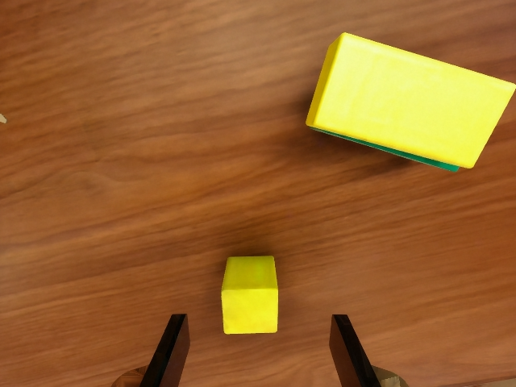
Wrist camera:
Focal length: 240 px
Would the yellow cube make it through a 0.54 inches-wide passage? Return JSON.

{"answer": false}

